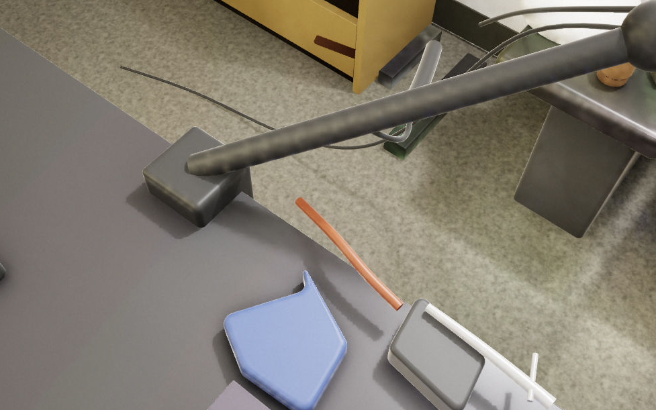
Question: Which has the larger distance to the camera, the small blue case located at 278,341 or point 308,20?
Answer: point 308,20

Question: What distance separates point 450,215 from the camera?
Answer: 158 centimetres

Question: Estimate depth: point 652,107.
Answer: 117 centimetres

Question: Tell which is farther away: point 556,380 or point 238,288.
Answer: point 556,380

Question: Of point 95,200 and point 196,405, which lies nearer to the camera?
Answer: point 196,405

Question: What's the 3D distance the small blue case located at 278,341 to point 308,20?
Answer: 127 centimetres

